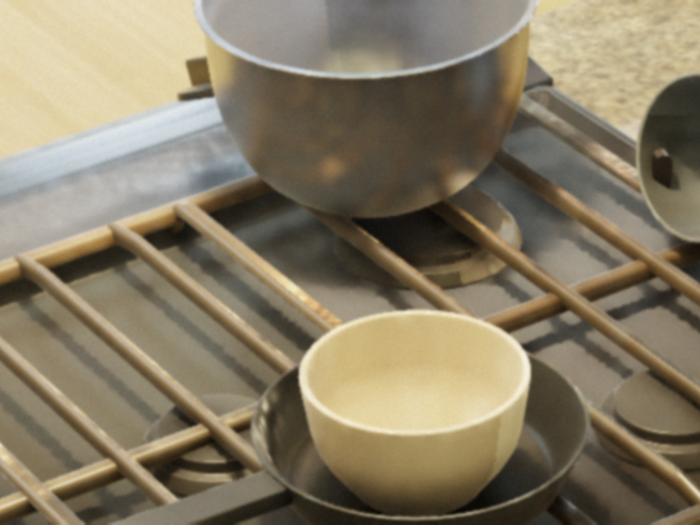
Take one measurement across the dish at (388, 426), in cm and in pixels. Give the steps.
True size ≈ 10.8 cm
Edge pixels: (306, 414), (523, 414)
Apparent size = 523 - 306 = 217 px
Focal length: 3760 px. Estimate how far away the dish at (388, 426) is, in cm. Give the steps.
Distance from the camera = focal length * true size / apparent size = 3760 * 10.8 / 217 = 187.1 cm
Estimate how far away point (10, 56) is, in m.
4.311
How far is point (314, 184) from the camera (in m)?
2.129
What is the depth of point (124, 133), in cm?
231.5
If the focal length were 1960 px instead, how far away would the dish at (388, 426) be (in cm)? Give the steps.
Distance from the camera = focal length * true size / apparent size = 1960 * 10.8 / 217 = 97.5 cm
